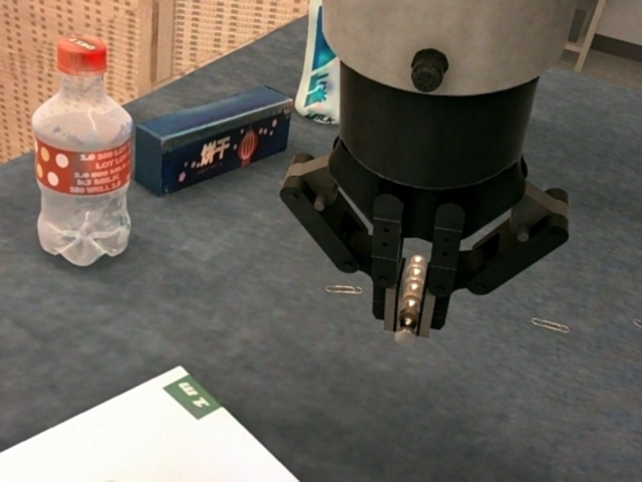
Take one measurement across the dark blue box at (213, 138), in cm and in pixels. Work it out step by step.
Physical size ~ 6.4 cm
Opposite edges: (202, 103), (224, 173)
Apparent size = sqrt((224 - 202)**2 + (173 - 103)**2) = 73 px
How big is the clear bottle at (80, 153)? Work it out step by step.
Physical size ~ 12.9 cm
Opposite edges: (78, 265), (83, 77)
Apparent size = sqrt((83 - 78)**2 + (265 - 77)**2) = 188 px
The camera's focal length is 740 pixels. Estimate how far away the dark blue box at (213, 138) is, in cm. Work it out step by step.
Depth = focal length * physical size / apparent size = 740 * 6.4 / 73 = 64.9 cm
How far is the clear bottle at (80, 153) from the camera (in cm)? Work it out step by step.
Depth = focal length * physical size / apparent size = 740 * 12.9 / 188 = 50.8 cm
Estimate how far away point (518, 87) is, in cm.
25.4
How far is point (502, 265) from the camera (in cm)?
33.4
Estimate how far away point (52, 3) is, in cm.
131.1
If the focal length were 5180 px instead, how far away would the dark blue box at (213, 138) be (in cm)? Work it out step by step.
Depth = focal length * physical size / apparent size = 5180 * 6.4 / 73 = 454.1 cm
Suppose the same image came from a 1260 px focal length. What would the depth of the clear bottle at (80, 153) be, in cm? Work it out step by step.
Depth = focal length * physical size / apparent size = 1260 * 12.9 / 188 = 86.5 cm
